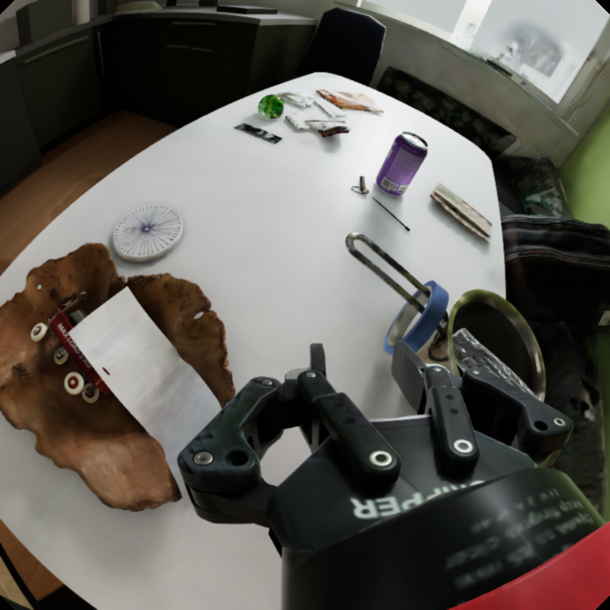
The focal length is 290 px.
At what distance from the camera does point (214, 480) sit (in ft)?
0.215

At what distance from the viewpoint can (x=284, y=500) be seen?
6.0 cm

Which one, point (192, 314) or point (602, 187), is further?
point (602, 187)

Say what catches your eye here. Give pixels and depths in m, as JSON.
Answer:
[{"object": "purple soda can", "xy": [408, 153], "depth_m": 0.438}, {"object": "toy cart", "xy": [60, 327], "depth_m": 0.213}, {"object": "flat whitish slab", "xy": [291, 94], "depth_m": 0.679}, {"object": "white paper", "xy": [178, 402], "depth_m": 0.236}, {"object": "flat bar", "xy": [252, 131], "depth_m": 0.540}, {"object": "white round disc", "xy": [140, 234], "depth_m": 0.348}]

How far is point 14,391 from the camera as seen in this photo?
0.183 m

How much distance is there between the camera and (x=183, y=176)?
0.431 m

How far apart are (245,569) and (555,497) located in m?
0.303

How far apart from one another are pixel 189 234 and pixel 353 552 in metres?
0.404

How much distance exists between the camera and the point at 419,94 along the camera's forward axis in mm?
1235

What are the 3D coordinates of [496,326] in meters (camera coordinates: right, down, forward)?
(0.258, 0.029, 0.331)

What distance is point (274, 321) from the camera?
1.118 ft

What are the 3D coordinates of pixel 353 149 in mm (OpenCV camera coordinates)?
(109, -354, 591)

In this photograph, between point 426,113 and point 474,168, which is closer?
point 474,168

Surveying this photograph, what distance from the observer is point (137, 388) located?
236 mm

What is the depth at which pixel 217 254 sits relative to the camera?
0.368 meters

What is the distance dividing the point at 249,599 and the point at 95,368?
27.2 centimetres

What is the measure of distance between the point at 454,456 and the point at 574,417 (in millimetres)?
780

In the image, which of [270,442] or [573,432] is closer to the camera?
[270,442]
